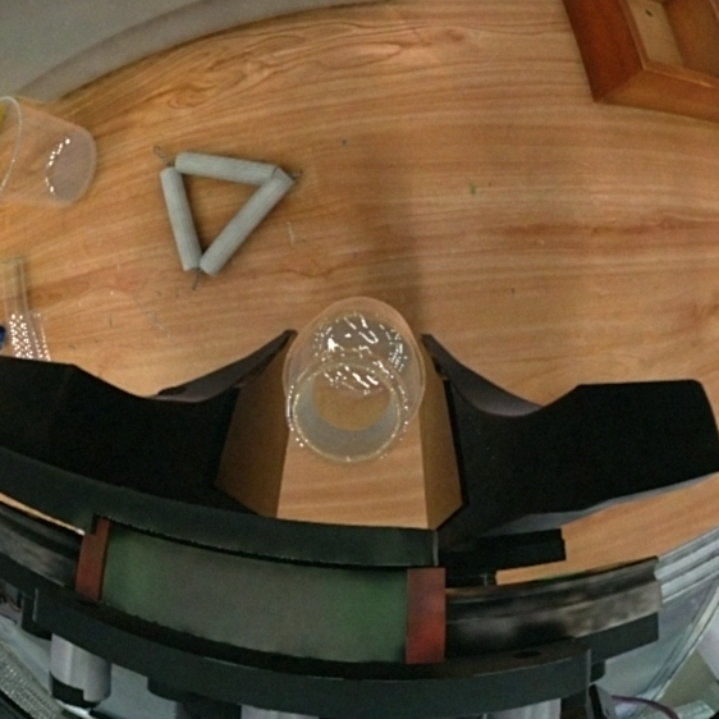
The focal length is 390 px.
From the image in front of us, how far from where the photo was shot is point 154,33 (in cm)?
12.6

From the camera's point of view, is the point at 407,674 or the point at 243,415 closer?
the point at 407,674

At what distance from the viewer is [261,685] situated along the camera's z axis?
0.02 meters

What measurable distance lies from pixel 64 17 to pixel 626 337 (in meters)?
0.33

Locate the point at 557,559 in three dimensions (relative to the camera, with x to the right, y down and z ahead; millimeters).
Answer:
(41, 43, 67)

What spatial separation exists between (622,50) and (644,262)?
0.381 ft

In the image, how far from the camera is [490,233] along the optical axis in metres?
0.17

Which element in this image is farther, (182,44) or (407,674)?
(182,44)

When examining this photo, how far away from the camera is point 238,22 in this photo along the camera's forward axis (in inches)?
5.43

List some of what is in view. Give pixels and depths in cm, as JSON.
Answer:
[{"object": "clear beaker", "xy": [329, 394], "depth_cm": 16.1}, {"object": "grey clay triangle", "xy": [228, 169], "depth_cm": 16.1}]

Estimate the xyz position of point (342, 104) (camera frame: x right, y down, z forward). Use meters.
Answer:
(-0.009, -0.125, 0.160)

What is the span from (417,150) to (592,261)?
4.28 inches

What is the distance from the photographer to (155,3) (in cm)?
9.8

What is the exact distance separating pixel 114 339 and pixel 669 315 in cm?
33.2

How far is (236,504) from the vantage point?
0.09 meters

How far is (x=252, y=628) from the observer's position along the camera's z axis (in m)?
0.02

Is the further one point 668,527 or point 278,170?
point 668,527

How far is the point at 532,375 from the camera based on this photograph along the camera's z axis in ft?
0.62
